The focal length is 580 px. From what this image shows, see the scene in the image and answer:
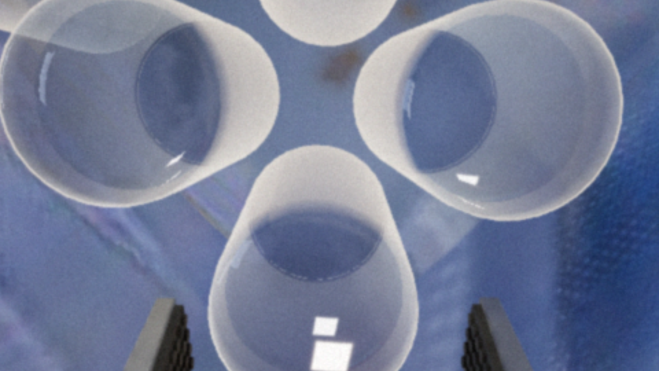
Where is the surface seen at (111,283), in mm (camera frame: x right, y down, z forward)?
(-73, 33, 195)

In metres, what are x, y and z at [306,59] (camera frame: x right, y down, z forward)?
(-0.010, -0.055, 0.255)

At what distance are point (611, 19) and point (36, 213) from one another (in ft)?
0.793

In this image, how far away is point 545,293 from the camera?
20.2 centimetres

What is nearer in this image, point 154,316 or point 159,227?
point 154,316

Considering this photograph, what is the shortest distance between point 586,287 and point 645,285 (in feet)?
0.063

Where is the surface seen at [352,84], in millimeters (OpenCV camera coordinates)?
(10, -44, 257)

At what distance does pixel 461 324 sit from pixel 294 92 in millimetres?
120

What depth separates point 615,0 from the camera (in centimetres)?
25.3

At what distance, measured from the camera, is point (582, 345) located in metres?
0.176

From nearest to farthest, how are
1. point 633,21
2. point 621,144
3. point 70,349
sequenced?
point 70,349, point 621,144, point 633,21

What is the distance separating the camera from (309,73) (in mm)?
256

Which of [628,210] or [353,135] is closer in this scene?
[628,210]

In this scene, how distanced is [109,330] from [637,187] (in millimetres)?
183

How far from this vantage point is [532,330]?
0.637 ft

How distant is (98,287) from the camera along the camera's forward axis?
18.9cm

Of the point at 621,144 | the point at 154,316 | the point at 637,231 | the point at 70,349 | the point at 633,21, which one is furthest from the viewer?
the point at 633,21

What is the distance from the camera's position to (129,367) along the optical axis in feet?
0.401

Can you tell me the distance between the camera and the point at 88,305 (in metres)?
0.182

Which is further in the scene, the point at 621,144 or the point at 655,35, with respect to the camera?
the point at 655,35

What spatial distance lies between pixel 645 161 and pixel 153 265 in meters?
0.183

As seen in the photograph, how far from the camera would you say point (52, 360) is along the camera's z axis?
0.525ft

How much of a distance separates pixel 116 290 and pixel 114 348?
0.89 inches
